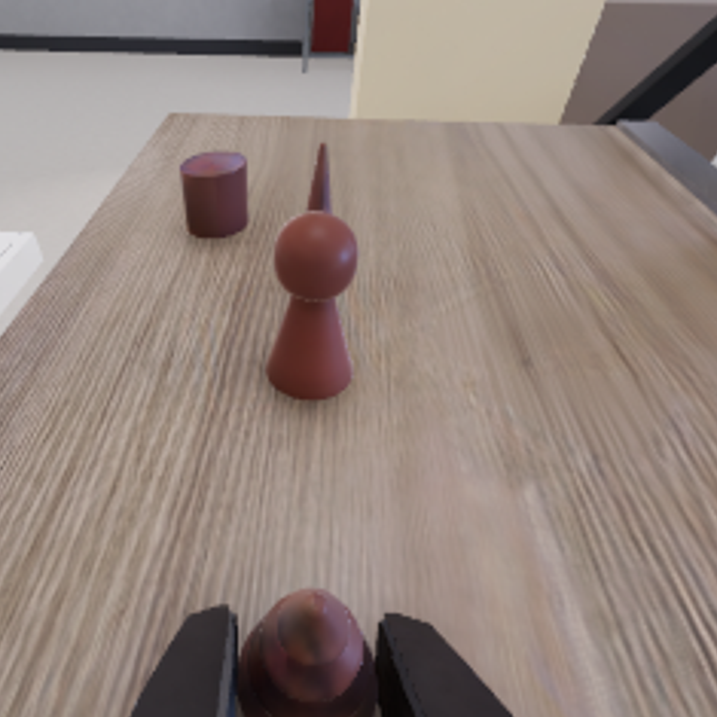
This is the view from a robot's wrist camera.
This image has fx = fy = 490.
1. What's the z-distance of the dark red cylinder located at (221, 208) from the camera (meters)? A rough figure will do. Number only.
0.29
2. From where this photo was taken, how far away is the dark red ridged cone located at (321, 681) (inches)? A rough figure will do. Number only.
4
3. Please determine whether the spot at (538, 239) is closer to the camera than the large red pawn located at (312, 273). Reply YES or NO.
NO
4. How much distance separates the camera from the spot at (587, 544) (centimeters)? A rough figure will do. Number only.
18
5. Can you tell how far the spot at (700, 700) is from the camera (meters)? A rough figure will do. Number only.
0.14
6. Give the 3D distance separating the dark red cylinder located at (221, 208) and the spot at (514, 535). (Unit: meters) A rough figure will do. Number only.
0.23
